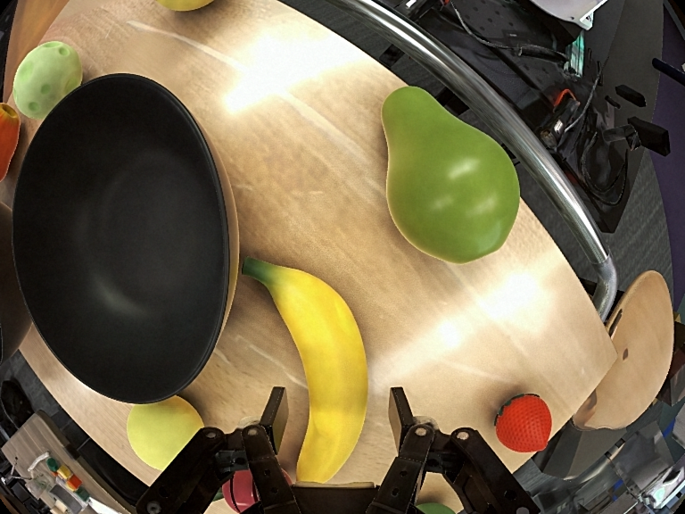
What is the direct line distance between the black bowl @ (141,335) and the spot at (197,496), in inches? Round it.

Approx. 5 inches

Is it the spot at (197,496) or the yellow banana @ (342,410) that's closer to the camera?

The spot at (197,496)

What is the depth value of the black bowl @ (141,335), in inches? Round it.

Approx. 6 inches

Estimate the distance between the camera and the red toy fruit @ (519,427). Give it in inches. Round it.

Approx. 6 inches

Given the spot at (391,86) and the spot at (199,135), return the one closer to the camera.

The spot at (199,135)

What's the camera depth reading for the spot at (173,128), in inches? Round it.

Approx. 5 inches

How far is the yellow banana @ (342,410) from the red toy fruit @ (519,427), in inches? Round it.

Approx. 5 inches

